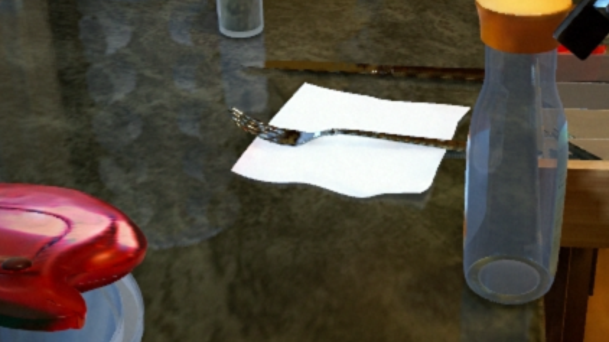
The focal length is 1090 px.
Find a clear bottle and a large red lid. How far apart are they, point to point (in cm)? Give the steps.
Clear bottle: pixel (507, 253), depth ≈ 63.5 cm
Large red lid: pixel (64, 230), depth ≈ 53.5 cm
Gap across the image ≈ 22.6 cm
Depth gap = 63.5 − 53.5 = 10.0 cm
Total distance = √(gap across the image² + depth gap²) = √(22.6² + 10.0²) = 24.7 cm
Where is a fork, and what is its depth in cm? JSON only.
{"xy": [292, 137], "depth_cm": 83.6}
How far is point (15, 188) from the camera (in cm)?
62.7
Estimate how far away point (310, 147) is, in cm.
83.0
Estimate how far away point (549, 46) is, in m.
0.581
